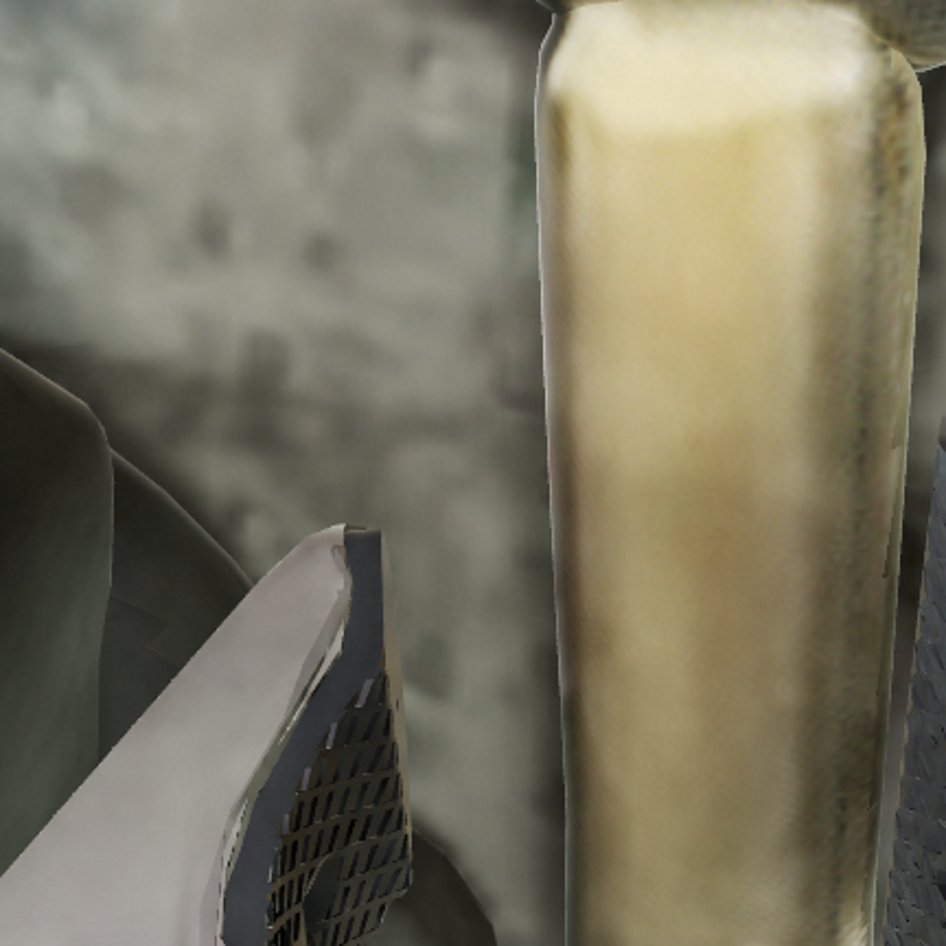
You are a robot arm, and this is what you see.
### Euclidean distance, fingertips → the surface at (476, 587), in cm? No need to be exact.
3 cm

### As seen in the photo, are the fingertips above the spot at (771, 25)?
no

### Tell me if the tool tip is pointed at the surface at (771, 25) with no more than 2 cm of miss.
no

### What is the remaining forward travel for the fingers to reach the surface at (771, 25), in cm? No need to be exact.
1 cm

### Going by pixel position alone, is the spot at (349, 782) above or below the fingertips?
below

